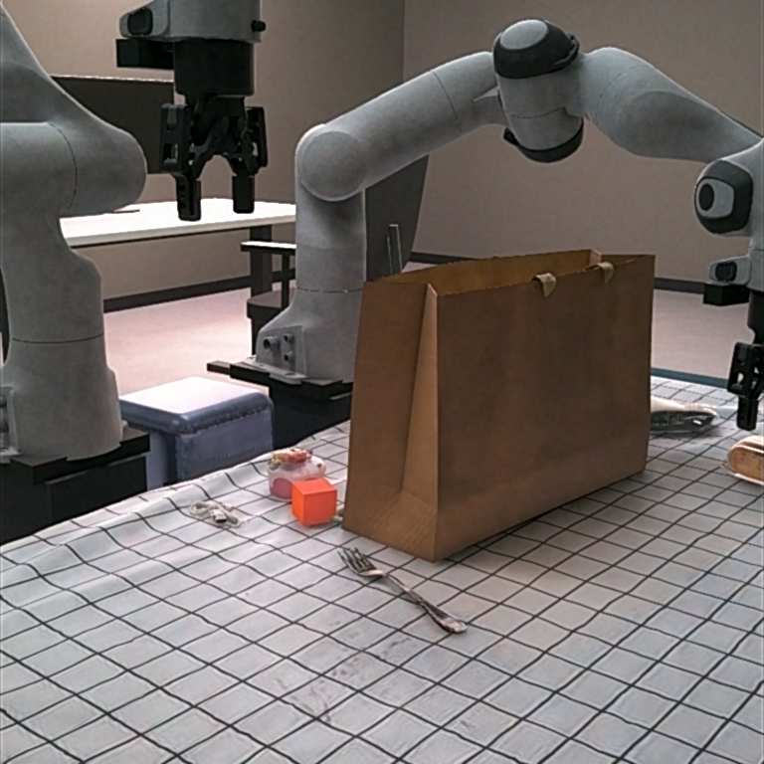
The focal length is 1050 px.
How wide is the orange cube block, so I know how far to open the claw?
A: 0.007 m
B: 0.013 m
C: 0.026 m
D: 0.050 m

D

What's the depth to the brown paper bag at (471, 410)?
A: 1.001 m
B: 4.404 m
C: 2.099 m
D: 0.477 m

A

